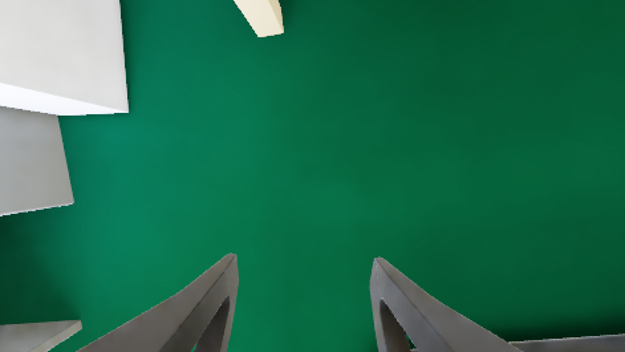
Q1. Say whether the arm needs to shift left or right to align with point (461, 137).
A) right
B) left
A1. A) right

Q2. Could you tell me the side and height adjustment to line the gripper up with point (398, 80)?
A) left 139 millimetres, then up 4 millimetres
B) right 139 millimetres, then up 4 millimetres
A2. B) right 139 millimetres, then up 4 millimetres

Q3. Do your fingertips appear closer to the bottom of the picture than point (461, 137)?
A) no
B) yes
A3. B) yes

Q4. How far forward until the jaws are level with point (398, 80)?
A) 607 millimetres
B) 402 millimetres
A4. B) 402 millimetres

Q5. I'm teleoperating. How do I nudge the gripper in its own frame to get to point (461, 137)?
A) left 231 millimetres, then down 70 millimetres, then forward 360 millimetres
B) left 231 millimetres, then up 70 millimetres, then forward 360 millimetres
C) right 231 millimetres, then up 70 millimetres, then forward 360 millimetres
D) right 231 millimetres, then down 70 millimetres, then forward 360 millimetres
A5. D) right 231 millimetres, then down 70 millimetres, then forward 360 millimetres

